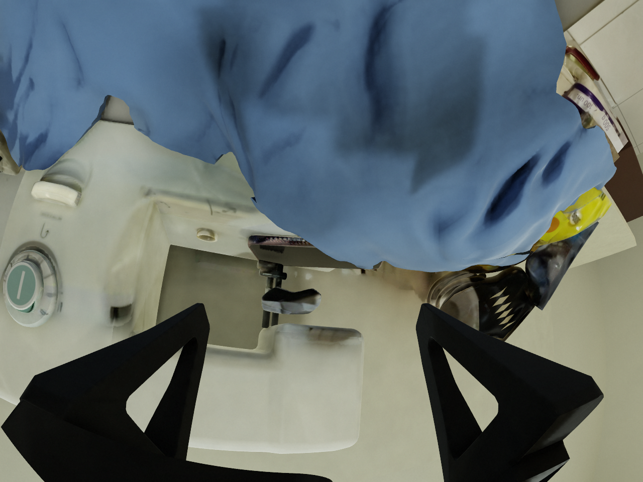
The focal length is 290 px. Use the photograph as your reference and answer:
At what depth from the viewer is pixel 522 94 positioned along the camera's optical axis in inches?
5.17

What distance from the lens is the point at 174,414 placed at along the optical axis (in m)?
0.08

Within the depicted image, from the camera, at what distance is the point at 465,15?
96 millimetres

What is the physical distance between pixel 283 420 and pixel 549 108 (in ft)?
1.01

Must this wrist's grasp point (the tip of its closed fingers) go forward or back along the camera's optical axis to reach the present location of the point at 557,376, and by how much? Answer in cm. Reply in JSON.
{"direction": "back", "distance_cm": 6.8}

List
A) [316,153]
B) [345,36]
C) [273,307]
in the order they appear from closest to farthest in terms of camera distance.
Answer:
1. [345,36]
2. [316,153]
3. [273,307]

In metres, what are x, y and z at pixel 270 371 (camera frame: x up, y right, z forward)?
(-0.110, -0.043, 0.228)

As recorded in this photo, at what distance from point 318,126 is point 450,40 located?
0.08 metres

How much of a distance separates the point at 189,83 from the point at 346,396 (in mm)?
279

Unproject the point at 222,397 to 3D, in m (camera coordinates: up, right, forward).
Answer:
(-0.127, -0.080, 0.206)

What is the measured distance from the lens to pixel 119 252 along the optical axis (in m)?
0.20

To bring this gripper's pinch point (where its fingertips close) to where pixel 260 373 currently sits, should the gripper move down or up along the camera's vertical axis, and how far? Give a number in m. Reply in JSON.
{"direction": "down", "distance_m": 0.080}

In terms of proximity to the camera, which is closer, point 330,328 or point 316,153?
point 316,153

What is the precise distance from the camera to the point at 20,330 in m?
0.14

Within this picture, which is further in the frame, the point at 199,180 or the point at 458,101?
the point at 199,180

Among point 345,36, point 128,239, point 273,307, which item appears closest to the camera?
point 345,36

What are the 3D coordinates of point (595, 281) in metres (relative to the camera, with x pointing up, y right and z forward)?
(-0.223, 1.493, 1.093)

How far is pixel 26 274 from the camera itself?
0.15 m

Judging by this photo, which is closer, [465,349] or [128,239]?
[465,349]

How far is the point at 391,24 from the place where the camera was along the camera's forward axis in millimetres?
100

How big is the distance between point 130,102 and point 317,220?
190 millimetres

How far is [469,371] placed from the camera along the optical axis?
0.238ft

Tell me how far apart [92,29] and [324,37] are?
0.16 metres

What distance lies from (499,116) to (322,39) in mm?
104

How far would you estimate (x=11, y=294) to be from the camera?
0.448 feet

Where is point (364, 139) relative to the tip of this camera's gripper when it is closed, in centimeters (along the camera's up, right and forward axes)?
(8.0, 2.5, 2.1)

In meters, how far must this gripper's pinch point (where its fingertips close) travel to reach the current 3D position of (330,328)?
0.16
